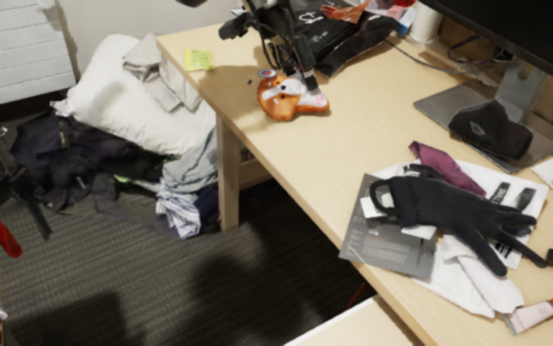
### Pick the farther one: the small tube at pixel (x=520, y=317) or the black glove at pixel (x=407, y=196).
The black glove.

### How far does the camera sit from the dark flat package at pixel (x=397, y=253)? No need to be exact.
0.65 m.

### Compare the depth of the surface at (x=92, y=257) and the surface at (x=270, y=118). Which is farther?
The surface at (x=92, y=257).

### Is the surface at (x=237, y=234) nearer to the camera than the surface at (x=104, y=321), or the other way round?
The surface at (x=104, y=321).

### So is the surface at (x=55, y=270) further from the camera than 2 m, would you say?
Nope.

